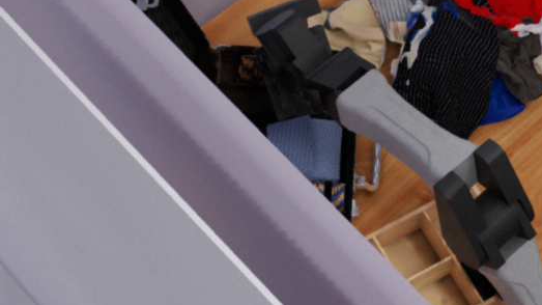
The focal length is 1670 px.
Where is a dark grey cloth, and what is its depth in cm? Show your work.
Position in the image: (525, 78)
Opposite edges: (515, 35), (525, 102)
Size in pixels = √((525 - 515)² + (102 - 35)²) = 68 px
Physical size ≈ 9.8 cm
Distance = focal length · physical size / size in pixels = 1670 · 9.8 / 68 = 240.7 cm
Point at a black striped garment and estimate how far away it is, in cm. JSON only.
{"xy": [454, 101], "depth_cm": 229.6}
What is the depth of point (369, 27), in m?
2.351
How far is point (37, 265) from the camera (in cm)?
194.3
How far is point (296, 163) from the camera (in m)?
2.247
